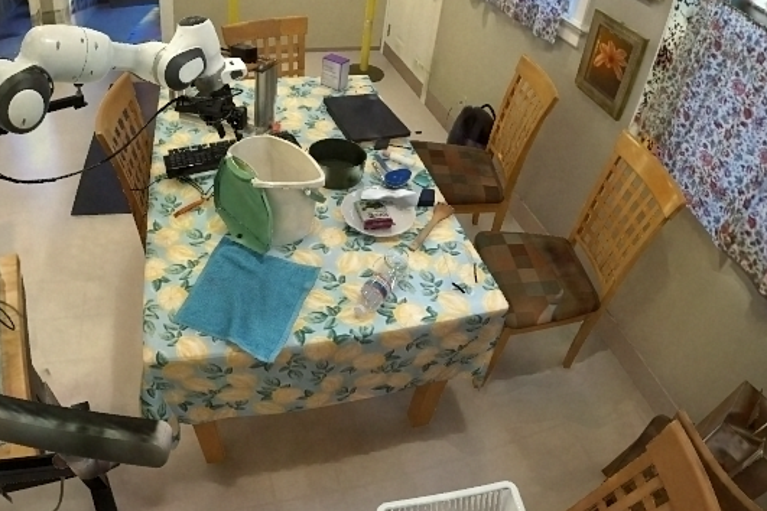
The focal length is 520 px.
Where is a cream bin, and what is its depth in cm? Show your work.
Pixel: (269, 175)
Opposite edges: (241, 243), (292, 142)
Size in the image = √((292 − 241)² + (243 − 142)²) = 113 px
Real size ≈ 30.8 cm
Depth = focal length × real size / size in the image = 520 × 30.8 / 113 = 141.7 cm
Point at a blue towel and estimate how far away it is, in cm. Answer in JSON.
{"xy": [263, 300], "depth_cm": 122.6}
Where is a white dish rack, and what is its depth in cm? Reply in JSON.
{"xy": [509, 497], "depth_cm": 106.4}
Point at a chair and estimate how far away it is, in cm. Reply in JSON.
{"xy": [559, 298], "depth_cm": 173.6}
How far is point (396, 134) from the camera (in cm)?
186.0
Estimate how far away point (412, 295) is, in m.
1.30
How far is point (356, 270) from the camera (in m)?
1.35
